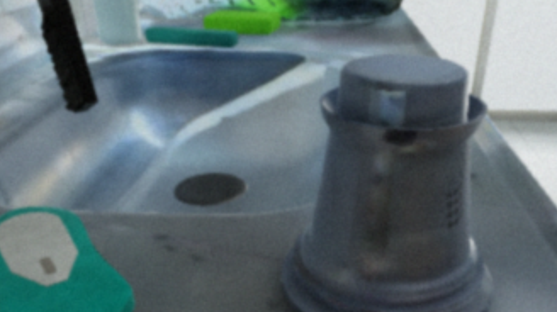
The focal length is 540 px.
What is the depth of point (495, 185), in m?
0.37
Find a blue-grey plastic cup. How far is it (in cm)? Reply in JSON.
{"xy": [408, 183], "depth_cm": 20.9}
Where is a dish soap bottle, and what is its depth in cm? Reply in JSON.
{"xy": [116, 11], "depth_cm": 75.1}
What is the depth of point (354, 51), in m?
0.73
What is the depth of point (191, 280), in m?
0.27
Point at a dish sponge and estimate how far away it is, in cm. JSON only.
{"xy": [218, 17], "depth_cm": 83.4}
